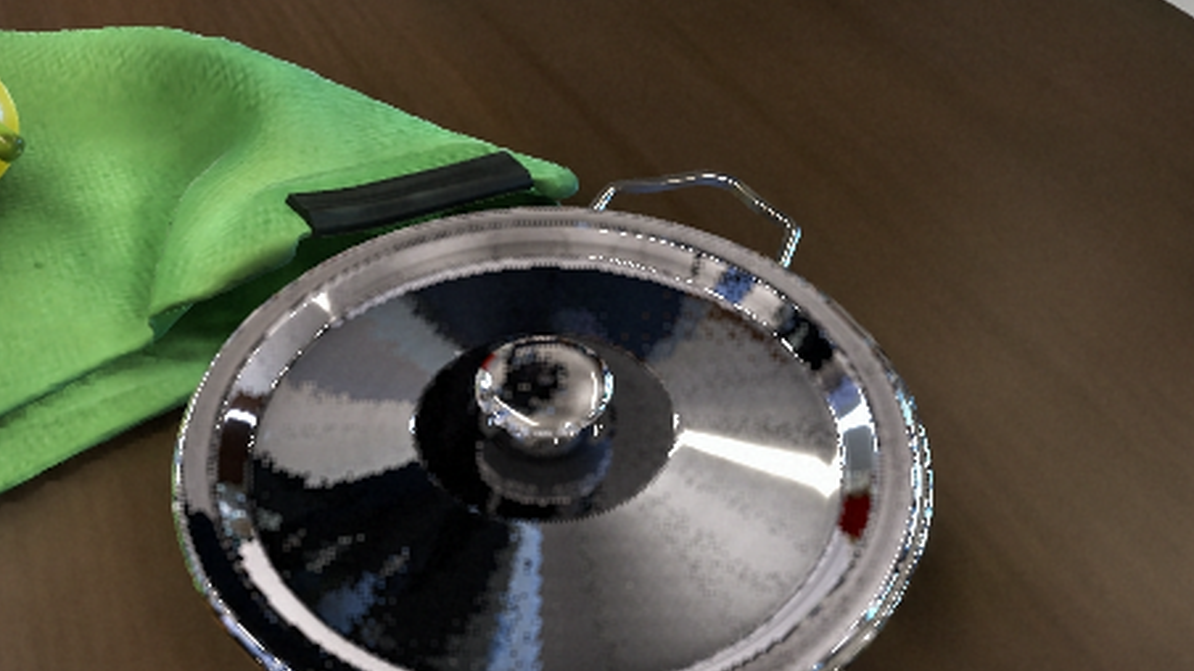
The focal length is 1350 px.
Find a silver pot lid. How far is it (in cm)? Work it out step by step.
Position in the image: (466, 429)
Edge pixels: (171, 478), (921, 478)
Size in the image = 921 - 171 = 750 px
Actual size: about 9.6 cm
Depth = focal length * actual size / size in the image = 1350 * 9.6 / 750 = 17.3 cm
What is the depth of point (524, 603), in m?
0.161
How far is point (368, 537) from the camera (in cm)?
16.9
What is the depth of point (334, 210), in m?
0.233
